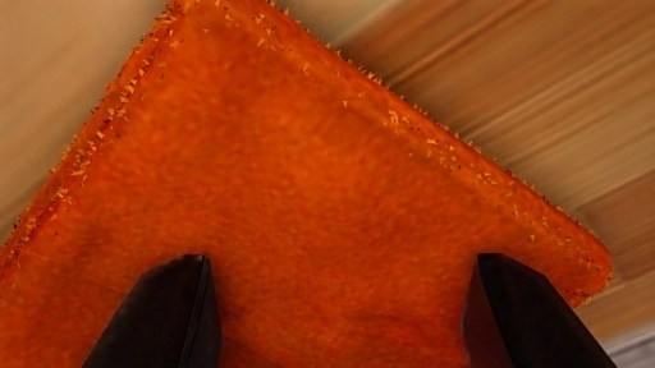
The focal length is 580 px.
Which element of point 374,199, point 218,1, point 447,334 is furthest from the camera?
point 447,334

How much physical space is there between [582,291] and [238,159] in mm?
77

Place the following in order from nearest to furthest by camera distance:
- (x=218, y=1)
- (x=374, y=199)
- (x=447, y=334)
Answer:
(x=218, y=1) → (x=374, y=199) → (x=447, y=334)

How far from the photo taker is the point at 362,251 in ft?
0.364

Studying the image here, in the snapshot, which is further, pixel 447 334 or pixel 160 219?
pixel 447 334

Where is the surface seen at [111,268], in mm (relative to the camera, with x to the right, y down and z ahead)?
(-42, 17, 115)

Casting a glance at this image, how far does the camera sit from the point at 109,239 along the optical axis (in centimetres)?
10.9

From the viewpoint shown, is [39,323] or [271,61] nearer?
[271,61]

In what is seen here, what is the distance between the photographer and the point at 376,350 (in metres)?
0.131

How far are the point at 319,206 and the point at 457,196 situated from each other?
0.026 metres

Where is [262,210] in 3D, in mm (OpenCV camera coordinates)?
(-12, 5, 106)

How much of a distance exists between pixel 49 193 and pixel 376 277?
65mm

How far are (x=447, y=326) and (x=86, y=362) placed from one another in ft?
0.241

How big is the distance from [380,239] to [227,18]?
5.0cm

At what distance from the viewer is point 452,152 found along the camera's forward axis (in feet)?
0.331

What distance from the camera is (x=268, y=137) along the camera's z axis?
0.096m

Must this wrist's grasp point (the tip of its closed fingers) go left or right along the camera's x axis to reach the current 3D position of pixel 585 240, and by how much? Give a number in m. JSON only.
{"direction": "right", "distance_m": 0.048}

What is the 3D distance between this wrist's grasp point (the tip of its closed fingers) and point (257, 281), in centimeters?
1.8

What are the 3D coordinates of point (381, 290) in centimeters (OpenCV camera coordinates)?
(1.1, 2.2, 11.9)

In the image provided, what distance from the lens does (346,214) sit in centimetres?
10.2

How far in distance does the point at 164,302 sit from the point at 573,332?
6.9 centimetres

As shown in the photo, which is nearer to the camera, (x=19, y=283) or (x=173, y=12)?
(x=173, y=12)

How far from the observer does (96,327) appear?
0.121m

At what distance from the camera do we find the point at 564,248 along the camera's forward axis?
4.55 inches

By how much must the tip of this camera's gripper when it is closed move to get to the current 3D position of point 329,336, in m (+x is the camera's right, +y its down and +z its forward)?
(-0.003, 0.012, 0.009)

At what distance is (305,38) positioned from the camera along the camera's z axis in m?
0.086
